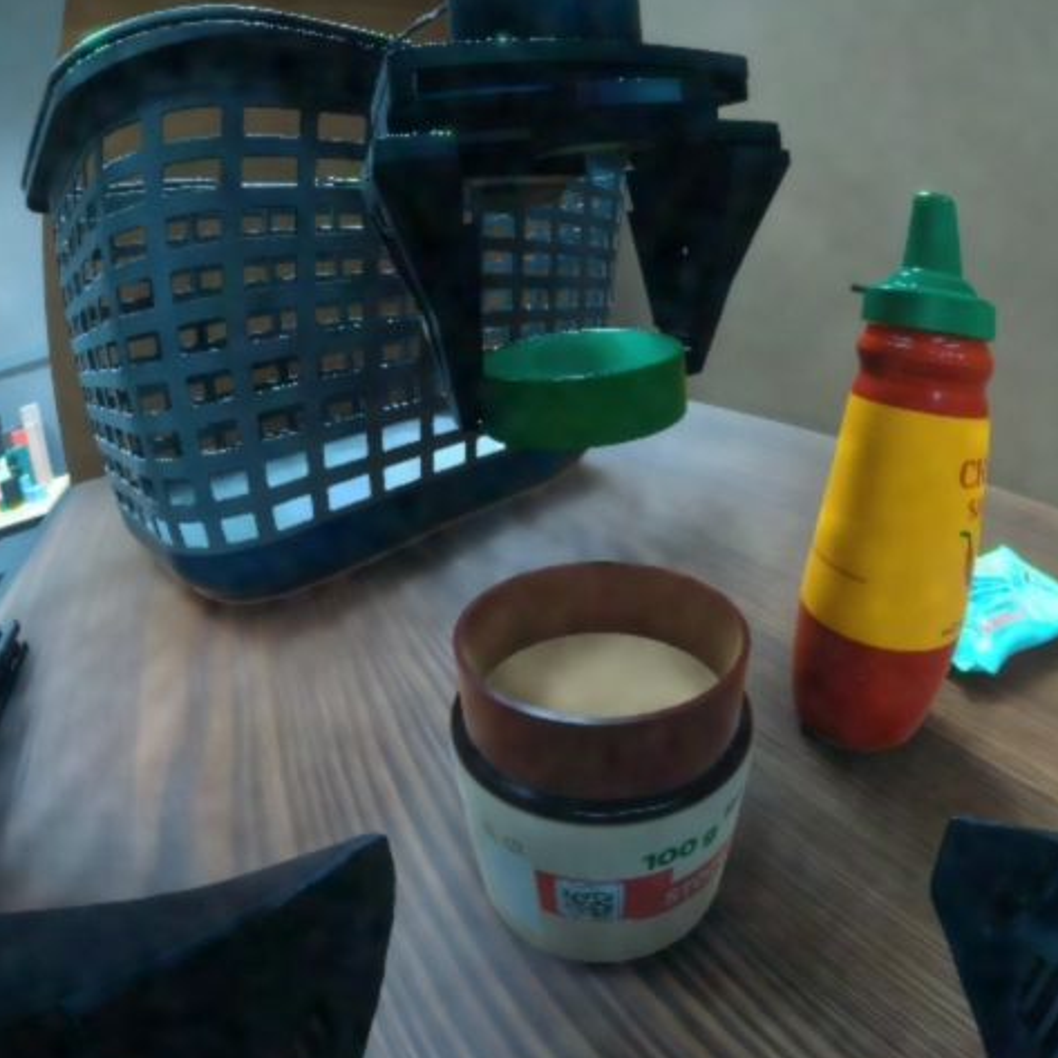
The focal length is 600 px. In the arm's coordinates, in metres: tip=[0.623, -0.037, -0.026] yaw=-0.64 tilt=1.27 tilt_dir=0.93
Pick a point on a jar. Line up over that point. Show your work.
Jar: pixel (640, 792)
Where the gripper would land: (652, 1042)
Gap right in the picture ≈ -0.005 m
Gap up in the picture ≈ 0.024 m
Picture right, in the arm's axes = (cos(yaw), sin(yaw)) = (cos(-0.64), sin(-0.64)) = (0.802, -0.597)
Picture up, in the arm's axes = (-sin(yaw), cos(yaw)) = (0.597, 0.802)
Move = gap right × picture right + gap up × picture up = -0.005 × (0.802, -0.597) + 0.024 × (0.597, 0.802) = (0.010, 0.022) m
Goal = tip + move = (0.623, -0.037) + (0.010, 0.022) = (0.633, -0.015) m
Distance to move = √(0.010² + 0.022²) = 0.024 m
Lined up before moving (within 0.02 m)? 0.024 ≥ 0.02, so no
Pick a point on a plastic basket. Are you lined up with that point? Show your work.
Plastic basket: pixel (370, 464)
Where the gripper would land: (652, 1042)
Gap right in the picture ≈ -0.130 m
Gap up in the picture ≈ 0.233 m
Picture right, in the arm's axes = (cos(yaw), sin(yaw)) = (cos(-0.64), sin(-0.64)) = (0.802, -0.597)
Picture up, in the arm's axes = (-sin(yaw), cos(yaw)) = (0.597, 0.802)
Move = gap right × picture right + gap up × picture up = -0.130 × (0.802, -0.597) + 0.233 × (0.597, 0.802) = (0.035, 0.264) m
Goal = tip + move = (0.623, -0.037) + (0.035, 0.264) = (0.658, 0.227) m
Distance to move = √(0.035² + 0.264²) = 0.266 m
Lined up (within 0.02 m)? 0.266 ≥ 0.02, so no
